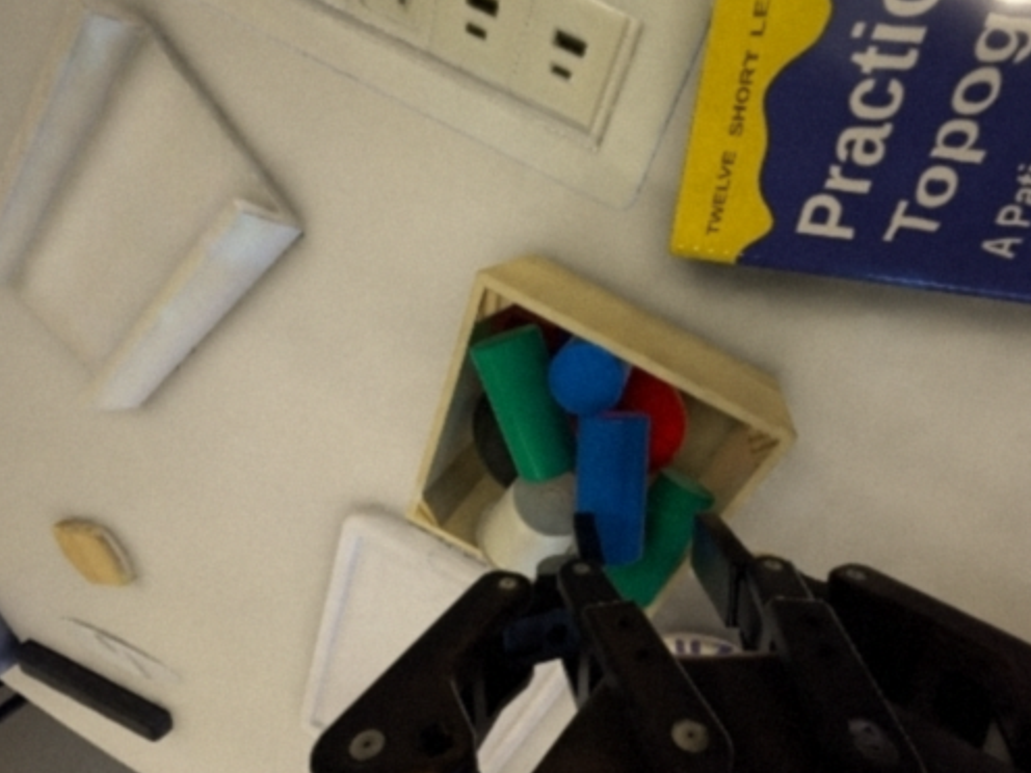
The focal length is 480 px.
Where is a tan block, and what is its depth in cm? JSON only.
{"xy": [104, 551], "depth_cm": 43.8}
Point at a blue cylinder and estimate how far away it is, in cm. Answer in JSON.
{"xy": [618, 449], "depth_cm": 18.4}
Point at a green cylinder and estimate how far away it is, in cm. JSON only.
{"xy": [512, 393], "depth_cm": 18.7}
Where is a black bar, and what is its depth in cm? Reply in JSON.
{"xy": [113, 701], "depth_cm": 58.3}
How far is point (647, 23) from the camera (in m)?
0.178
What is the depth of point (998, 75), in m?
0.134
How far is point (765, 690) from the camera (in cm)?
8.5
